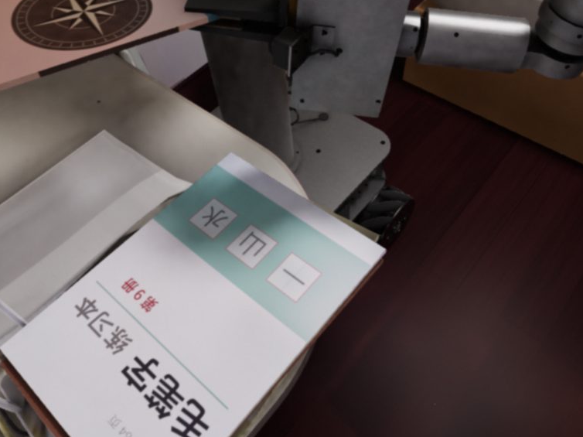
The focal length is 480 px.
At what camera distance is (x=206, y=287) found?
0.453 metres

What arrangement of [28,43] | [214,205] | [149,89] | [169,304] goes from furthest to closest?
[149,89], [214,205], [169,304], [28,43]

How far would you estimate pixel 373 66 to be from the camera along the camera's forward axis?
403 mm

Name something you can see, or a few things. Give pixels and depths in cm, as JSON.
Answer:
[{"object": "white plastic cover", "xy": [59, 250], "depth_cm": 56.8}]

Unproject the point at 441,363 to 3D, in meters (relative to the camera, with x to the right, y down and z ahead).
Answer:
(0.382, 0.369, 1.222)

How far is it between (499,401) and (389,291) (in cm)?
37.7

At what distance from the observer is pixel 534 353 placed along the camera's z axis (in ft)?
4.005

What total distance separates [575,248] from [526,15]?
26.56 inches

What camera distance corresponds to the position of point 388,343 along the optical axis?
1.261 metres

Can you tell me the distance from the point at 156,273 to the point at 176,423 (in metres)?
0.142

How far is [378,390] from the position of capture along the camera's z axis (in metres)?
1.197

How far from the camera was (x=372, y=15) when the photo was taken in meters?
0.366

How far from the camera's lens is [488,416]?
114.6cm

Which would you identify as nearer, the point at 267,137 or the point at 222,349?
the point at 222,349

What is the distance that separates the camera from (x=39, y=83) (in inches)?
30.80

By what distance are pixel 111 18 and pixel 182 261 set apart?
223 millimetres

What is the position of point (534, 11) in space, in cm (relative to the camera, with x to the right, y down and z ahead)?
(67.2, -57.0, 132.6)

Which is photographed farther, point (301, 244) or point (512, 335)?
point (512, 335)
